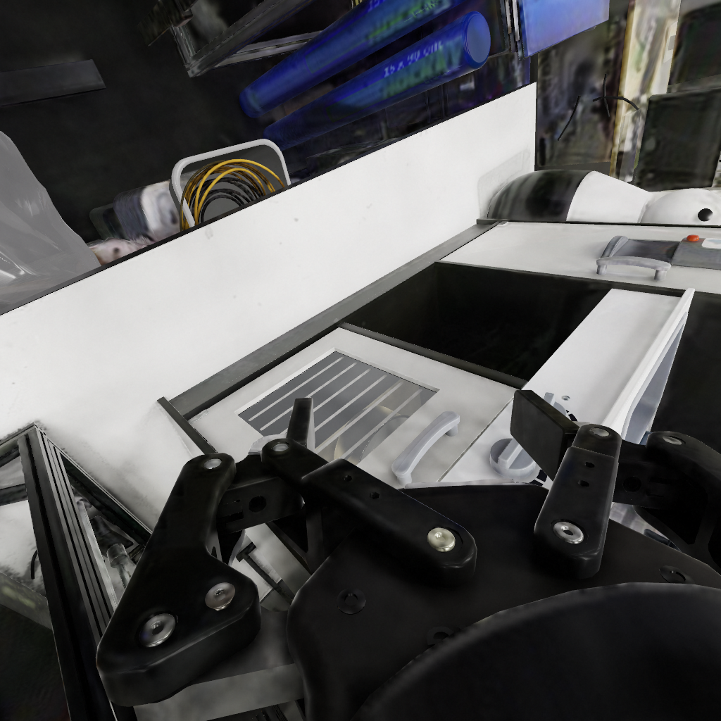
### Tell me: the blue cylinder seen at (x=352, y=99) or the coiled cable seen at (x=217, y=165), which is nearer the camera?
The coiled cable.

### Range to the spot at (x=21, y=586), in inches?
19.2 in.

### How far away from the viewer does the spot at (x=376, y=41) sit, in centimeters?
82.5 cm.

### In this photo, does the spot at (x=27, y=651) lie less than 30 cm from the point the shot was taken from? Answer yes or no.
No.

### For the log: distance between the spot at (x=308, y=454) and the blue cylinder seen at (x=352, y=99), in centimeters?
111.2 cm.

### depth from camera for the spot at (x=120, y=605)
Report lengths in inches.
2.5 in.

